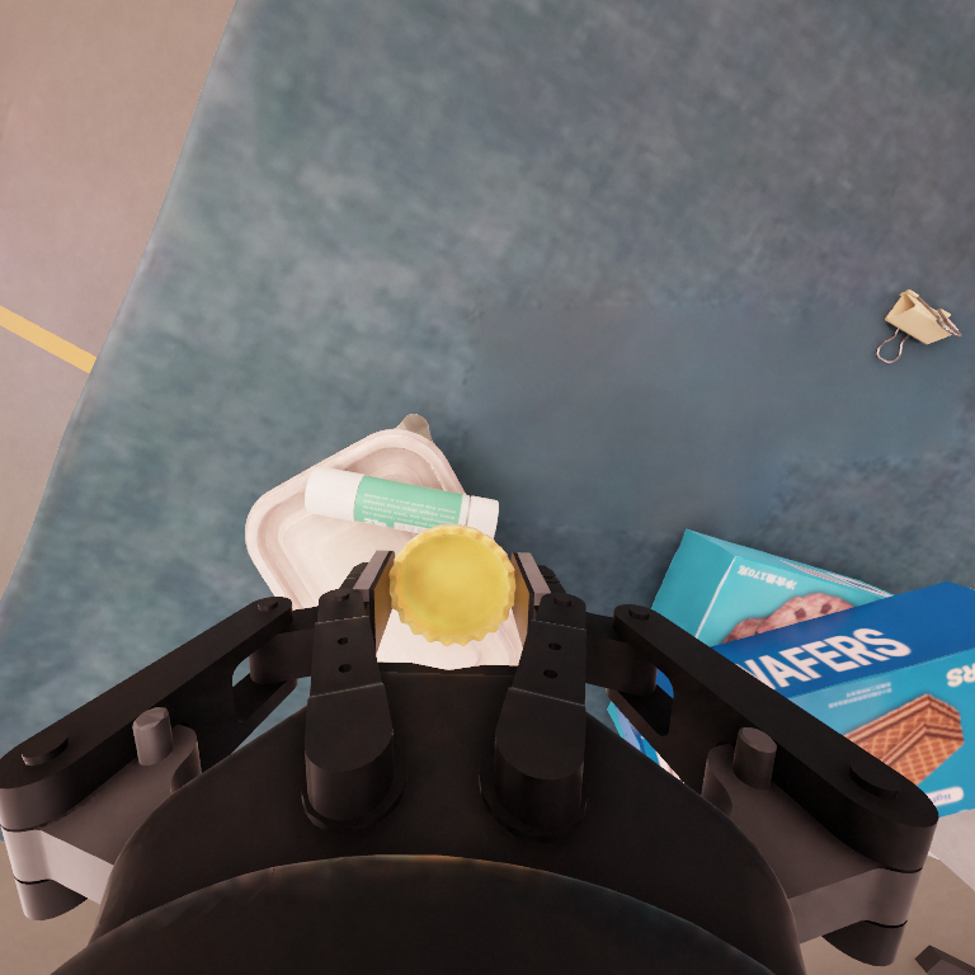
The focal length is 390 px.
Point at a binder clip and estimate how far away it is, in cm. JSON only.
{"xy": [912, 319], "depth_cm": 24.0}
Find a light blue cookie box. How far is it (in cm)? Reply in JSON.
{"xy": [730, 582], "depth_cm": 23.3}
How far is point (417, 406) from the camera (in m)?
0.270
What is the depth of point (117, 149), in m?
0.888
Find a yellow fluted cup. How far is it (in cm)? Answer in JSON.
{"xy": [447, 583], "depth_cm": 14.9}
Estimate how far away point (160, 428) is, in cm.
27.8
